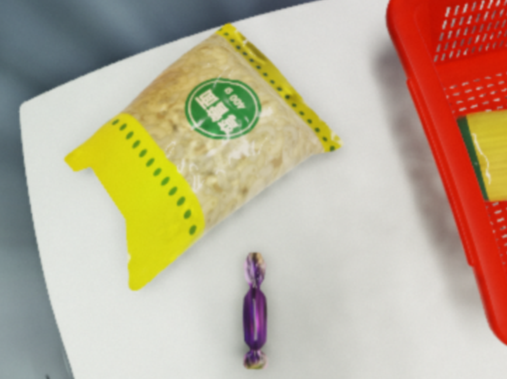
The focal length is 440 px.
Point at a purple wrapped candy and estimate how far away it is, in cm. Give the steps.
Location: (257, 334)
Endpoints: (255, 252), (255, 369)
Apparent span = 369 - 252 = 117 px
Real span ~ 9.6 cm
Distance = focal length * real span / apparent span = 440 * 9.6 / 117 = 36.1 cm
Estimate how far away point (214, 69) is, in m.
0.323
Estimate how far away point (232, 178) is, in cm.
32.1
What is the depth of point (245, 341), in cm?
34.6
